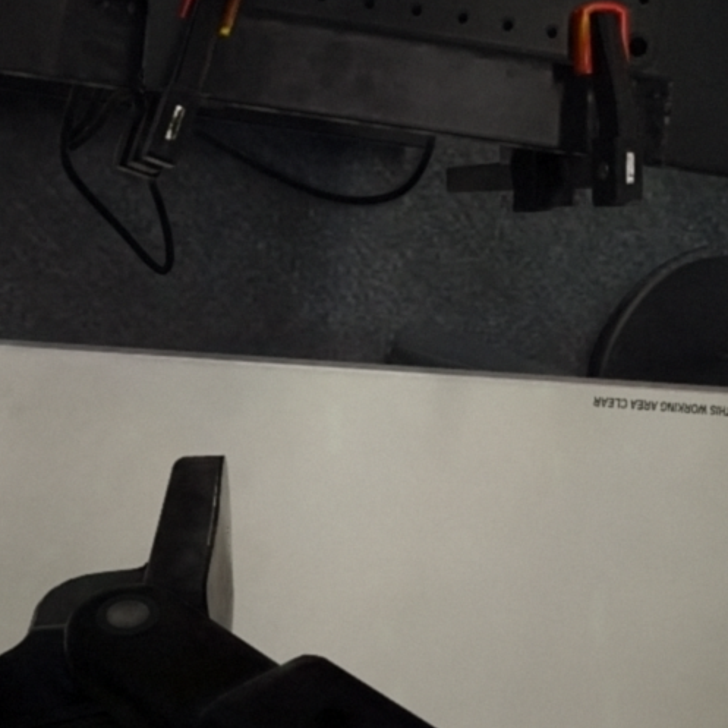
Question: Need to align with point (274, 90): what's my horizontal and vertical correction (cm)?
Answer: left: 3.9 cm, then up: 0.9 cm

Question: Need to align with point (235, 9): what's my horizontal and vertical correction (cm)?
Answer: left: 5.7 cm, then up: 5.0 cm

Question: In the direction the fingers point, how far is point (235, 9) ahead of the jaws (cm)?
Answer: about 41.8 cm

Question: Report the distance point (274, 90) lies ahead of the fingertips along the gripper's heading. Use cm.
Answer: about 44.0 cm

